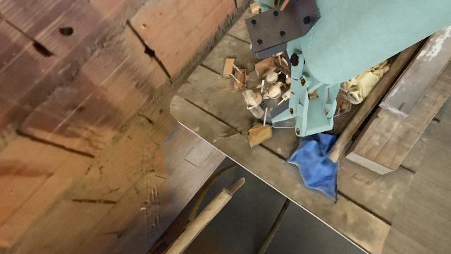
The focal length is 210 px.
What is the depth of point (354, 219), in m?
0.347
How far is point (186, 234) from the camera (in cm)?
32.3
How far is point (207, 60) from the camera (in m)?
0.544
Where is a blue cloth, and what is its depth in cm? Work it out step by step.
Pixel: (316, 156)
Endpoints: (296, 164), (339, 167)
Apparent size = sqrt((339 - 296)^2 + (167 - 164)^2) = 43 px
Physical size ≈ 7.4 cm
Distance from the camera = focal length * physical size / apparent size = 210 * 7.4 / 43 = 36.1 cm
